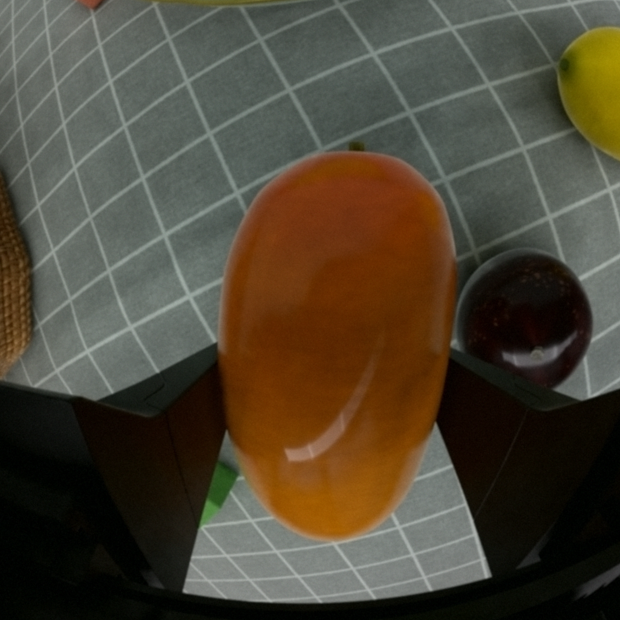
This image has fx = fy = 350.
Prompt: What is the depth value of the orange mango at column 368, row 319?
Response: 6.0 cm

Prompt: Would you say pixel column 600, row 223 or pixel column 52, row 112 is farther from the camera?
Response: pixel column 52, row 112

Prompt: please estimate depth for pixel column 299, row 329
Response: 6.1 cm

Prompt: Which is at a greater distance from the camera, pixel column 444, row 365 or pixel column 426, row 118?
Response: pixel column 426, row 118

